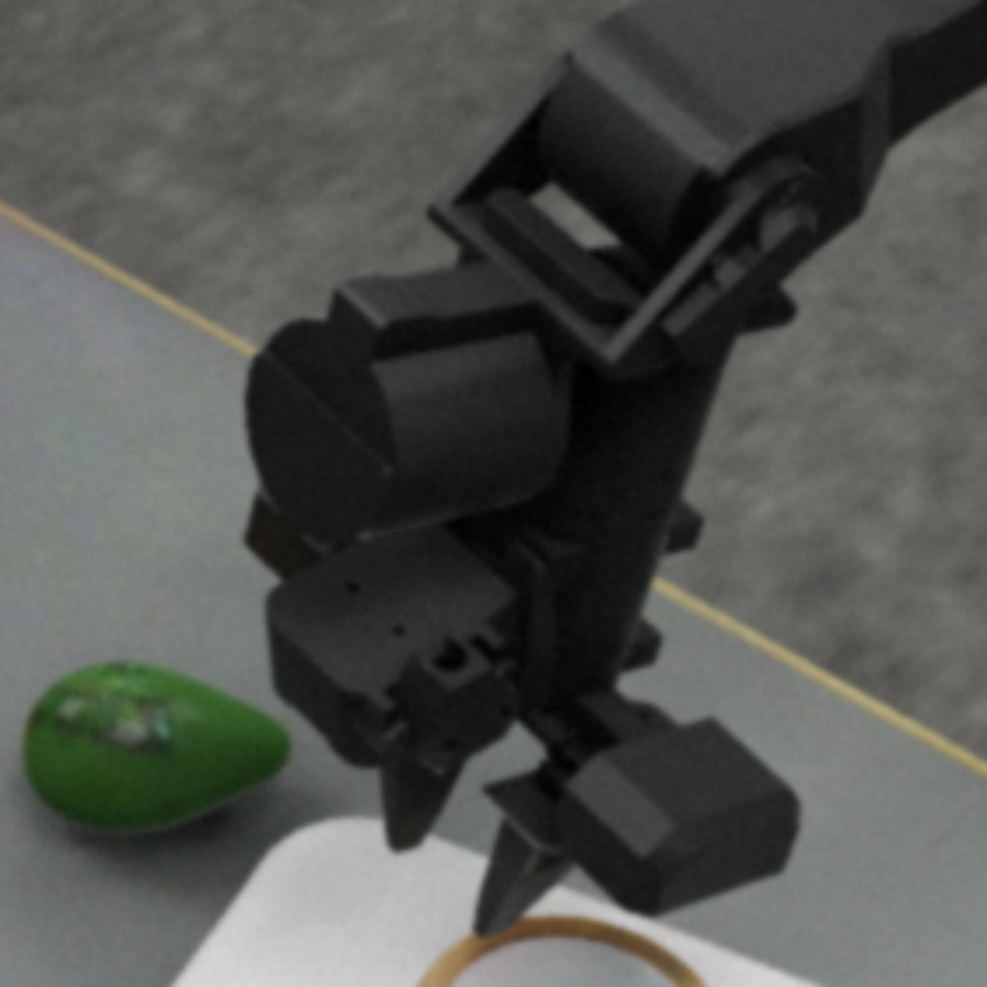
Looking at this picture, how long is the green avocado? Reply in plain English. Around 0.09m, longest side.
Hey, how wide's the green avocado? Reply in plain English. Maybe 0.06m.
